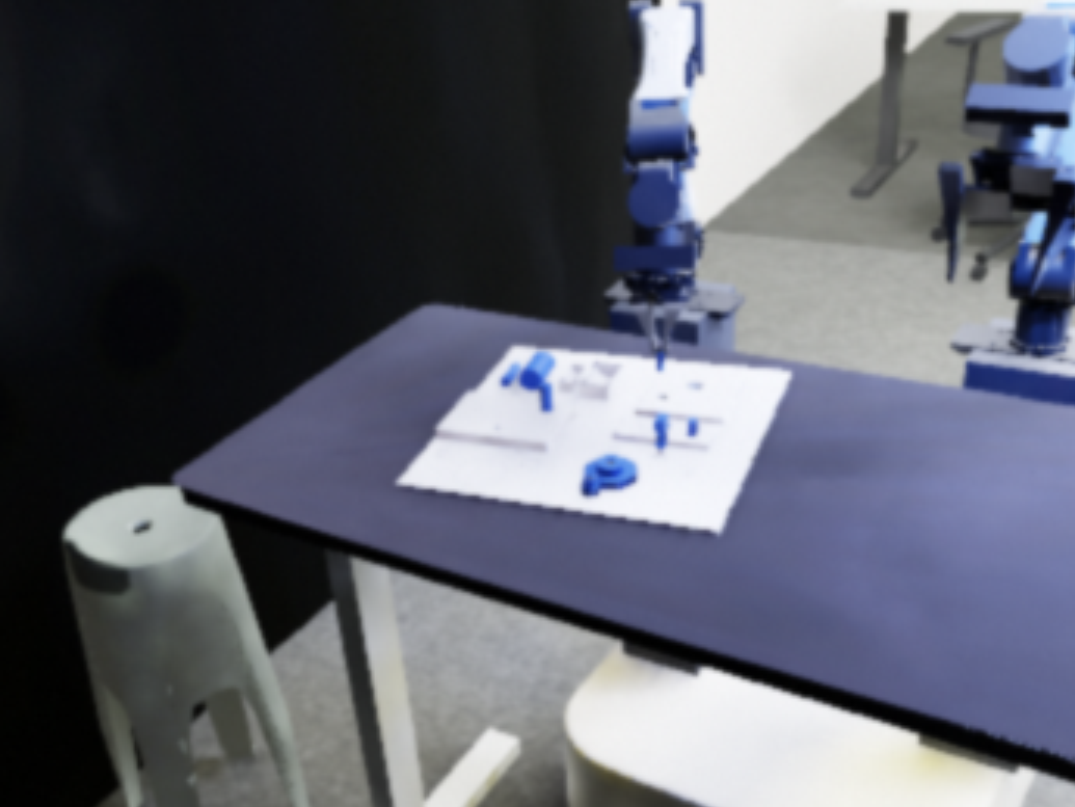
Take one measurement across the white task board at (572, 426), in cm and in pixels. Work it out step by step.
True size ≈ 38.2 cm
Edges: (452, 409), (756, 454)
Size in pixels = √((756 − 452)² + (454 − 409)²) = 307 px
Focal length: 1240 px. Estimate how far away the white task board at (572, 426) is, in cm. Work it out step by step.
Depth = focal length × true size / size in pixels = 1240 × 38.2 / 307 = 154.3 cm
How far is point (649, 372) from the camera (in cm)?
163.9
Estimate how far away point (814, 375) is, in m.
1.587
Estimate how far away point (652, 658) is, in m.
2.147
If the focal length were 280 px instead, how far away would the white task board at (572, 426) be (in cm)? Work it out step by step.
Depth = focal length × true size / size in pixels = 280 × 38.2 / 307 = 34.8 cm
